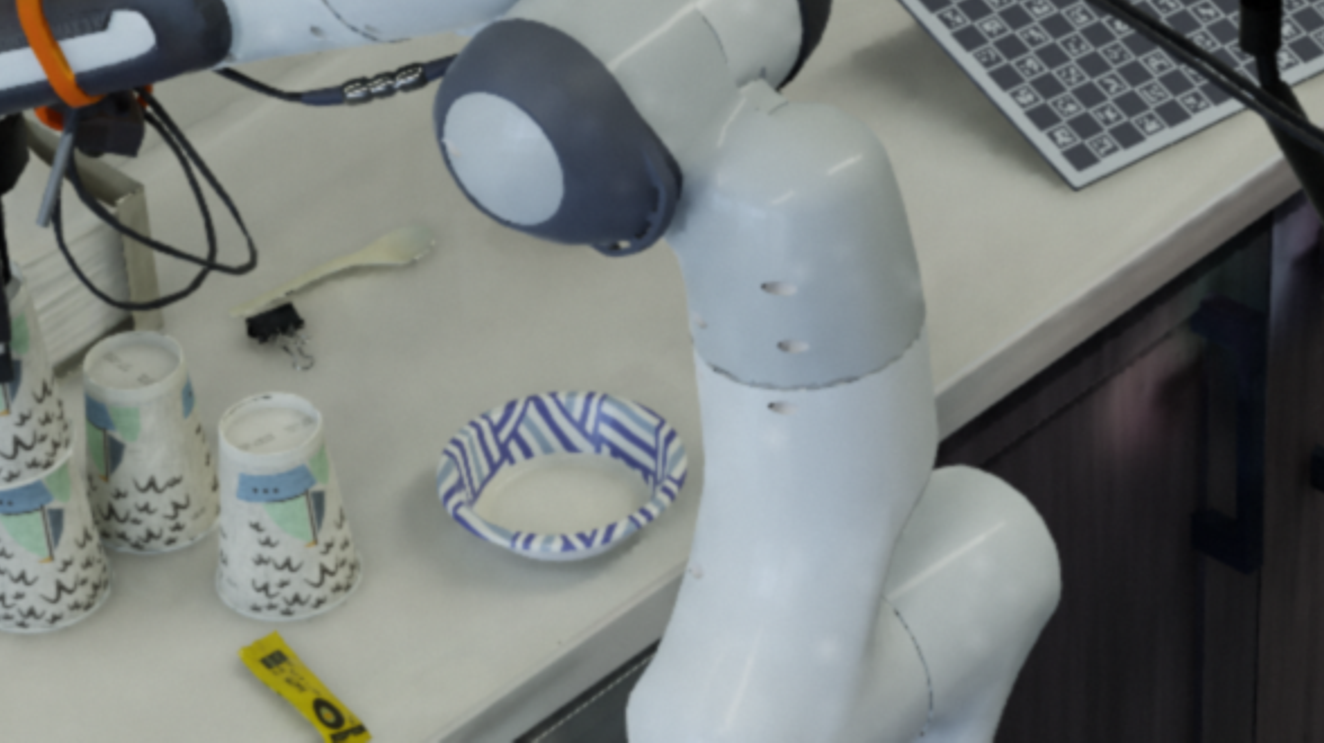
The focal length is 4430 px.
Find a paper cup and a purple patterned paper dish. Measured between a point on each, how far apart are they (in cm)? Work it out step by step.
Paper cup: at (48, 566), depth ~ 260.1 cm
Purple patterned paper dish: at (512, 487), depth ~ 269.8 cm
Offset across the image ~ 27.5 cm
Depth offset = 269.8 - 260.1 = 9.7 cm
Distance = sqrt(offset across the image**2 + depth offset**2) = sqrt(27.5**2 + 9.7**2) = 29.2 cm
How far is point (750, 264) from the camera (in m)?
2.005
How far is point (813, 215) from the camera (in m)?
1.991
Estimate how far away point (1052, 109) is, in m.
2.950
